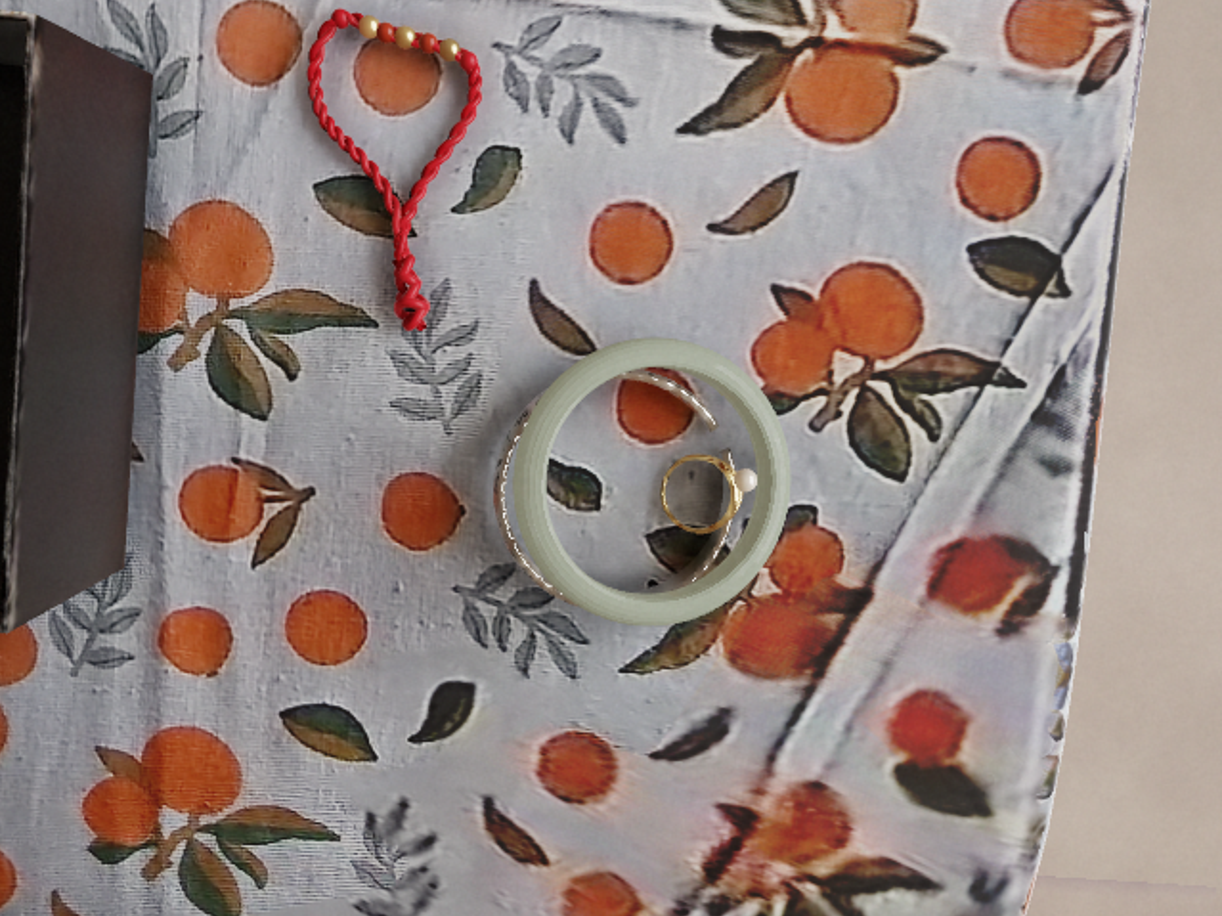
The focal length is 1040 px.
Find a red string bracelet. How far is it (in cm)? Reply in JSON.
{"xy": [347, 18], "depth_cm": 26.3}
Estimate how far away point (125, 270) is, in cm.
26.4
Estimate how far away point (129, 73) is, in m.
0.26
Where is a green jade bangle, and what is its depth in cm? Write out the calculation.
Pixel: (586, 588)
Edge pixels: (651, 337), (651, 624)
Size in the image = 624 - 337 = 287 px
Physical size: about 7.3 cm
Depth = focal length * physical size / size in the image = 1040 * 7.3 / 287 = 26.5 cm
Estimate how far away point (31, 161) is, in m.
0.22
